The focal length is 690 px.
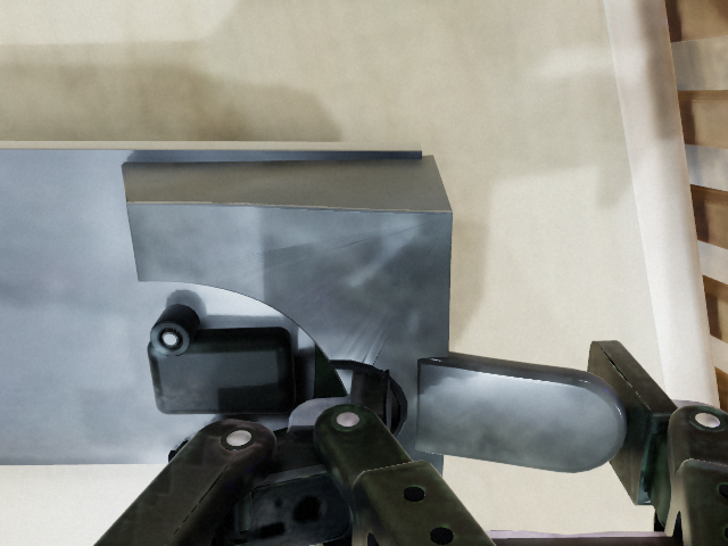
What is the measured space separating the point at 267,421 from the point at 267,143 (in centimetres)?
8.1

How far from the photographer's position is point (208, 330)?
0.188m

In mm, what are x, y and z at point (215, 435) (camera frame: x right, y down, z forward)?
(-25, 27, 117)

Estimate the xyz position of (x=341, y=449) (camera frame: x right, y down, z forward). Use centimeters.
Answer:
(-0.4, 2.9, 11.2)

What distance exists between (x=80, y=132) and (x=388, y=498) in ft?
0.528

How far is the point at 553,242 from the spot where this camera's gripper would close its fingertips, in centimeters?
6.7

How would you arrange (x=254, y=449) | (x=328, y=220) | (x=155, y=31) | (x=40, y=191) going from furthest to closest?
1. (x=155, y=31)
2. (x=40, y=191)
3. (x=328, y=220)
4. (x=254, y=449)

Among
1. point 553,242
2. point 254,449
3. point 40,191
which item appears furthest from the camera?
point 553,242

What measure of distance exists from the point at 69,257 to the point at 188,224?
6.2 cm

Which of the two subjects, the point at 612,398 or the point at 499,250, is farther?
the point at 499,250

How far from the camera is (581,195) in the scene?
21.6 cm

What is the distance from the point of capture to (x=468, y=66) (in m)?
0.204

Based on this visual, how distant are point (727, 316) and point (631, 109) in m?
0.139

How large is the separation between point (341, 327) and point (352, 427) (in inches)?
1.16

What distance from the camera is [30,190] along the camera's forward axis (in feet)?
0.577

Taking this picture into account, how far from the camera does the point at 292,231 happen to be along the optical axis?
0.453 feet

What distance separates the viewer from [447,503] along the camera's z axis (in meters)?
0.092

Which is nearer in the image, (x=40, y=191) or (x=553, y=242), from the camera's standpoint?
(x=40, y=191)

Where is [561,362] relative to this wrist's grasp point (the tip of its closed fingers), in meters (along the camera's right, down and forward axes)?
(0.037, 0.007, 0.061)

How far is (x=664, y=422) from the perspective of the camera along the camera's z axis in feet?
0.425

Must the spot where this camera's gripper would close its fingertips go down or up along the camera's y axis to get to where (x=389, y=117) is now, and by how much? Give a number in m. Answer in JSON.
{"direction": "up", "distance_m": 0.070}

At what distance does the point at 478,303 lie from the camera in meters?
0.225

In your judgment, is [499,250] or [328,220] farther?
[499,250]

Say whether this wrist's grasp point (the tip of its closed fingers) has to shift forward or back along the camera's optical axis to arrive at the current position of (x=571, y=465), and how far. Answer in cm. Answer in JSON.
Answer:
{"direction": "back", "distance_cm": 2.5}

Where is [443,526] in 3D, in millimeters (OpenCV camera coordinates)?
(10, 32, 87)

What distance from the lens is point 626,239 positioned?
0.724ft
